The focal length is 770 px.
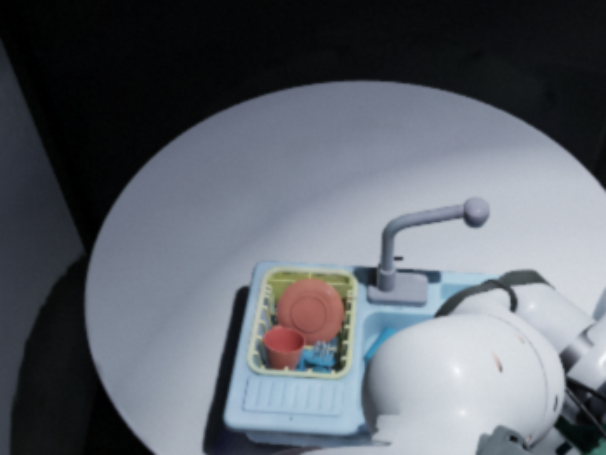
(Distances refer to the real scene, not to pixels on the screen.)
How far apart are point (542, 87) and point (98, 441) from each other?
1541mm

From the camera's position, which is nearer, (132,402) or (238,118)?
(132,402)

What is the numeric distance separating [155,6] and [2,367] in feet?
2.790

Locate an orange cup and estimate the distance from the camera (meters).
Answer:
(275, 341), 1.100 meters

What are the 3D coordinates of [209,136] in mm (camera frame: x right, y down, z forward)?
(-176, -173, 1487)

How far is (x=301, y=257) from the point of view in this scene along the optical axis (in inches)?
50.57

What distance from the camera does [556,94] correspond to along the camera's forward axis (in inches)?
76.44

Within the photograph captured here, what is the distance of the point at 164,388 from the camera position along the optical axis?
1.141 m

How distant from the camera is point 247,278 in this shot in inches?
49.67

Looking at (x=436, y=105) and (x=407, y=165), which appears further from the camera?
(x=436, y=105)

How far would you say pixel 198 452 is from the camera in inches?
42.26

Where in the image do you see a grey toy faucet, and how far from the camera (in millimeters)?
(415, 292), 1088 millimeters

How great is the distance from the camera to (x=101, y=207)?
90.58 inches

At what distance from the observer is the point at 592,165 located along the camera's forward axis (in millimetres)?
2175

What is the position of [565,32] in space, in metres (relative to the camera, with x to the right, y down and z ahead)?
(0.627, -0.468, 1.796)

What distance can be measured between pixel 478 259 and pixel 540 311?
1.631 feet

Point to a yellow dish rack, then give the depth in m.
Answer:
(276, 282), 1.126 m

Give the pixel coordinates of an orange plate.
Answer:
(320, 306)

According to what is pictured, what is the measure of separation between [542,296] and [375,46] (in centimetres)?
117.8

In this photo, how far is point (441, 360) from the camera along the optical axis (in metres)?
0.482

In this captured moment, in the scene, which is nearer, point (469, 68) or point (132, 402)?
point (132, 402)
